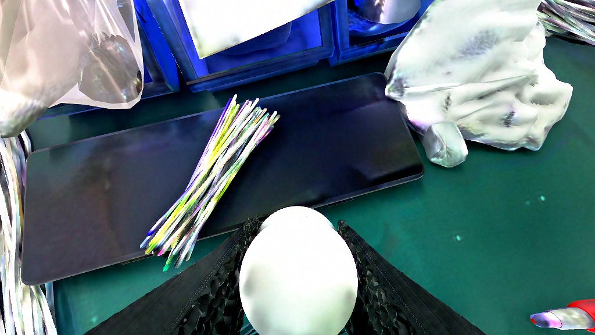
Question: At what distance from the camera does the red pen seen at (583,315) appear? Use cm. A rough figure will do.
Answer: 10

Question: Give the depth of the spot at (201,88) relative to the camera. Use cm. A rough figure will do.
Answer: 15

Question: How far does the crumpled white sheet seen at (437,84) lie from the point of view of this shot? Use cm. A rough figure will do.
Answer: 15

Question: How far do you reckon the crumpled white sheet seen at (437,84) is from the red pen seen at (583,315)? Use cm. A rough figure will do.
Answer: 16

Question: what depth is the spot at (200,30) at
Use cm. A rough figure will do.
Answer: 13

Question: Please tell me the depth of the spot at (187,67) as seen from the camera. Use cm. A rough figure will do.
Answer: 14

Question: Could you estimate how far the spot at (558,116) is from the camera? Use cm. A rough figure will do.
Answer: 17

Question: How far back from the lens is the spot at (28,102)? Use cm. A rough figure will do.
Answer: 13

